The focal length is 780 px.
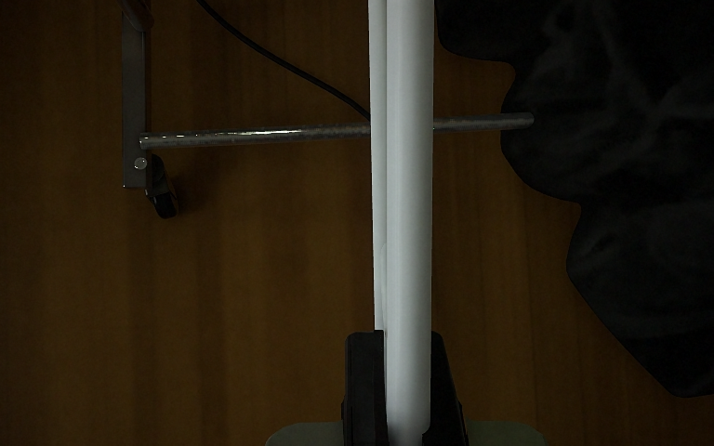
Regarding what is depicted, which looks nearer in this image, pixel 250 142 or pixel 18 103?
pixel 250 142

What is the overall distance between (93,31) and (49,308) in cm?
33.9

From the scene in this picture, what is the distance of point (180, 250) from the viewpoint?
933mm

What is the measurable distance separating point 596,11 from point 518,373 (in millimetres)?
431

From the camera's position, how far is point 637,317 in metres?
0.851

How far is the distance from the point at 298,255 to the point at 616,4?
45.0 centimetres

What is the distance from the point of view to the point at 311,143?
94.7cm

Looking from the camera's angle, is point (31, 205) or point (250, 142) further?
point (31, 205)

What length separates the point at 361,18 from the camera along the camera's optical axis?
0.960m

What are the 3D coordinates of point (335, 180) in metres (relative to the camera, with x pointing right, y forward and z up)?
(-0.027, 0.946, 0.052)

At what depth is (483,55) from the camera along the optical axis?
89.2 centimetres

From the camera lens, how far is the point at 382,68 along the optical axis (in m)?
0.179

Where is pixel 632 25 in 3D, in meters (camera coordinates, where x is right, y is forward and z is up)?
(0.255, 0.719, 0.183)

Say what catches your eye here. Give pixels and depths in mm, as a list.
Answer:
- white coat hanger (394,229): 110 mm
- metal clothes rack (135,31): 844 mm

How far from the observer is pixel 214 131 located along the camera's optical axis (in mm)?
832

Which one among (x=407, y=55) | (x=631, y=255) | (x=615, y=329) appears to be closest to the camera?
(x=407, y=55)

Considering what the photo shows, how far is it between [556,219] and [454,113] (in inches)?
7.13

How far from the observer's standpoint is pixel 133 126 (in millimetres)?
837
